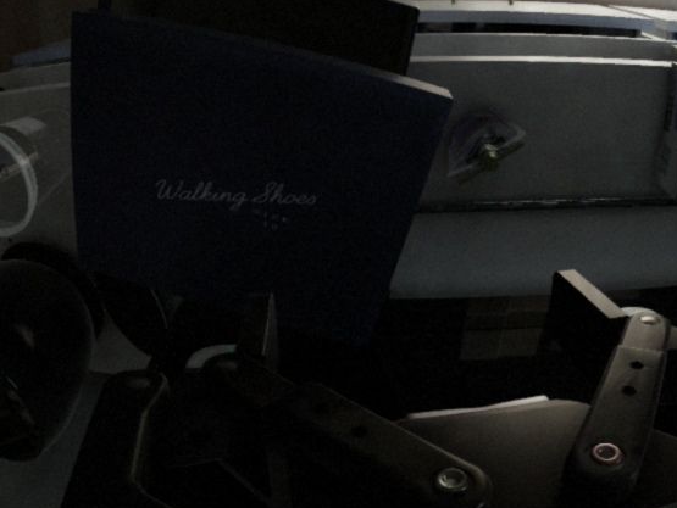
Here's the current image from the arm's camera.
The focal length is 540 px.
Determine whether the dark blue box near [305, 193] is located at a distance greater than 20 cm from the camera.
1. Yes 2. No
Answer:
1
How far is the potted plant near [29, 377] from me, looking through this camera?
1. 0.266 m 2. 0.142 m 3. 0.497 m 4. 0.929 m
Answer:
3
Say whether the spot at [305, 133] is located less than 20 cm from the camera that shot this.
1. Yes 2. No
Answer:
2
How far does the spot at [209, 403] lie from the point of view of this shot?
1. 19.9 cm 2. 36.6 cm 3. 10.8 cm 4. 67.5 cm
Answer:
3
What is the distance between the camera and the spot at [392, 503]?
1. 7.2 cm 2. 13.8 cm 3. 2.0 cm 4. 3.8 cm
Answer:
1
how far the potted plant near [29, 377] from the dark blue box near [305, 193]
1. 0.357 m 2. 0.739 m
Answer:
1
